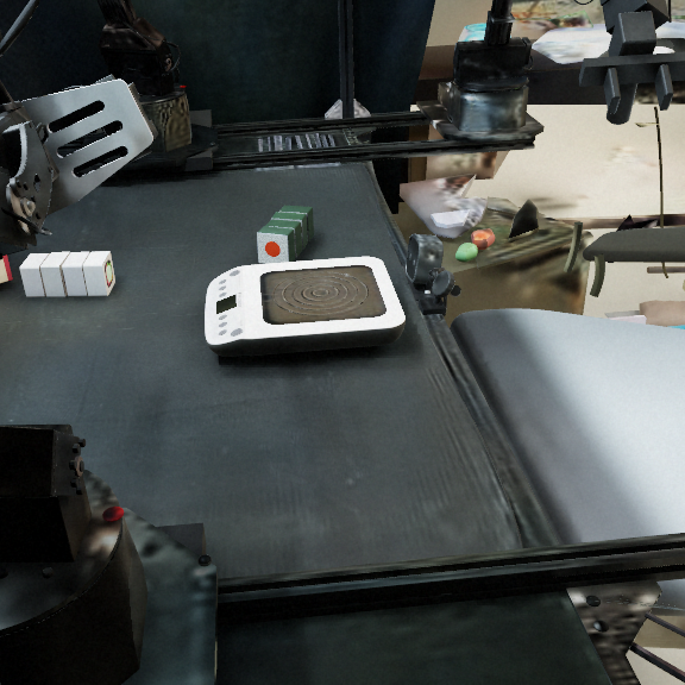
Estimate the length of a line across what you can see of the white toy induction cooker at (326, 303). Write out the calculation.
Real size ≈ 18.3 cm
Opposite edges: (204, 314), (398, 298)
Apparent size = √((398 - 204)² + (314 - 298)²) = 195 px
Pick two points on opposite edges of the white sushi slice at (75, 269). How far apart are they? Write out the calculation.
Real size ≈ 4.8 cm
Opposite edges: (74, 296), (76, 252)
Apparent size = √((76 - 74)² + (296 - 252)²) = 44 px
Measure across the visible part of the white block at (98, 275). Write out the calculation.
Real size ≈ 4.9 cm
Opposite edges: (95, 252), (102, 295)
Apparent size = √((102 - 95)² + (295 - 252)²) = 44 px
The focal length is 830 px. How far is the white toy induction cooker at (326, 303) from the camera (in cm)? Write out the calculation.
Distance from the camera = focal length × real size / apparent size = 830 × 18.3 / 195 = 77.9 cm
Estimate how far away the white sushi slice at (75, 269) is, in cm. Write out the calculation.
Distance from the camera = focal length × real size / apparent size = 830 × 4.8 / 44 = 90.5 cm
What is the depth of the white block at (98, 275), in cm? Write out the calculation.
Distance from the camera = focal length × real size / apparent size = 830 × 4.9 / 44 = 92.4 cm
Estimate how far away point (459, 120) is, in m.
1.265
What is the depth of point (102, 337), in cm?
81.3
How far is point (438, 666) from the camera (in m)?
0.466
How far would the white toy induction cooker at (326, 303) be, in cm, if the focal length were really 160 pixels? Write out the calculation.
Distance from the camera = focal length × real size / apparent size = 160 × 18.3 / 195 = 15.0 cm
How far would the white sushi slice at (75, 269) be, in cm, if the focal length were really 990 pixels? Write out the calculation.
Distance from the camera = focal length × real size / apparent size = 990 × 4.8 / 44 = 108.0 cm
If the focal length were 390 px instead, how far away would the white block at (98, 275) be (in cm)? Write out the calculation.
Distance from the camera = focal length × real size / apparent size = 390 × 4.9 / 44 = 43.4 cm
